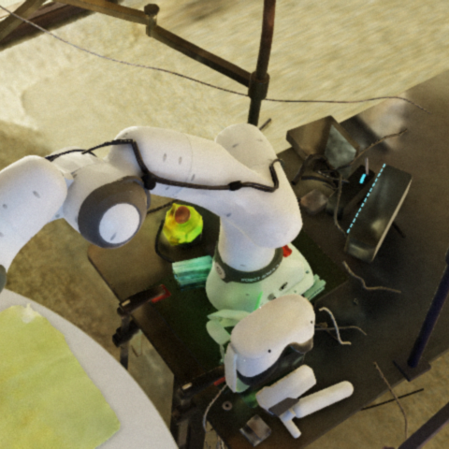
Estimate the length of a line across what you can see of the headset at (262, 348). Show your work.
Real size ≈ 17.7 cm
Edge pixels: (223, 363), (314, 331)
Size in pixels = sqrt((314 - 223)^2 + (363 - 331)^2) = 96 px
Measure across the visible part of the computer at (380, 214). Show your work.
Real size ≈ 7.7 cm
Edge pixels: (362, 205), (392, 220)
Size in pixels = sqrt((392 - 362)^2 + (220 - 205)^2) = 34 px
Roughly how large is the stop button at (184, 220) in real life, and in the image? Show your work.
Real size ≈ 8.8 cm
Edge pixels: (179, 245), (187, 206)
Size in pixels = sqrt((187 - 179)^2 + (245 - 206)^2) = 40 px
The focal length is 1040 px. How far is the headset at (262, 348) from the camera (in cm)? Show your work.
Distance from the camera = focal length * real size / size in pixels = 1040 * 17.7 / 96 = 191.8 cm
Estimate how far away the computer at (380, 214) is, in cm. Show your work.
Distance from the camera = focal length * real size / size in pixels = 1040 * 7.7 / 34 = 235.5 cm
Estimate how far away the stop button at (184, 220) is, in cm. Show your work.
Distance from the camera = focal length * real size / size in pixels = 1040 * 8.8 / 40 = 228.8 cm
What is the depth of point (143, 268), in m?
2.178
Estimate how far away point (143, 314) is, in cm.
211.0
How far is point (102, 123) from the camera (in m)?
3.417
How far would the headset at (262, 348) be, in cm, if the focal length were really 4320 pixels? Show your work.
Distance from the camera = focal length * real size / size in pixels = 4320 * 17.7 / 96 = 796.5 cm
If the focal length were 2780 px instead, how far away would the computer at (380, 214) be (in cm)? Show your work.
Distance from the camera = focal length * real size / size in pixels = 2780 * 7.7 / 34 = 629.6 cm
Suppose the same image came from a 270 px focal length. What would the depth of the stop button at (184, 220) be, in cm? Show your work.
Distance from the camera = focal length * real size / size in pixels = 270 * 8.8 / 40 = 59.4 cm
